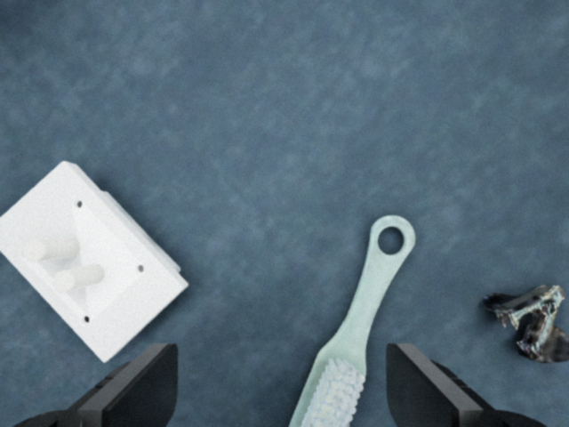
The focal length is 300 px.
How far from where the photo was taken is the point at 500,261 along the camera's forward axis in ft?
0.67

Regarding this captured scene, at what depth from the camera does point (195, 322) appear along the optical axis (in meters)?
0.20

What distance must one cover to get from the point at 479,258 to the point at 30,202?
0.913 ft

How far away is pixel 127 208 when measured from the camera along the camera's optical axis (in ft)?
0.66

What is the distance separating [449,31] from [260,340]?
24.9 centimetres

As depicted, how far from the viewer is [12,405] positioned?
19.4 cm

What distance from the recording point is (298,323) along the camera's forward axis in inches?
7.82

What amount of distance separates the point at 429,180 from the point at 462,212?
0.102 feet

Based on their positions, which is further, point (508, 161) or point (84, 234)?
point (508, 161)

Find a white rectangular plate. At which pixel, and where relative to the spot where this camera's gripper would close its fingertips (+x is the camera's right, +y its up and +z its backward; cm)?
(85, 236), offset (-10.9, 3.9, -6.9)

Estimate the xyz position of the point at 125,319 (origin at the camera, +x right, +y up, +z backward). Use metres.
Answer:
(-0.087, -0.058, -0.164)

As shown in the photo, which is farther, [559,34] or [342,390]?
[559,34]

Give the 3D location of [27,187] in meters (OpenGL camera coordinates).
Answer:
(-0.172, 0.018, -0.199)

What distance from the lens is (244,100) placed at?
204 millimetres

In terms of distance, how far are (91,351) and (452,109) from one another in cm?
29.2

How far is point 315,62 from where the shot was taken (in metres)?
0.21

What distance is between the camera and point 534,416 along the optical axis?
0.20 meters
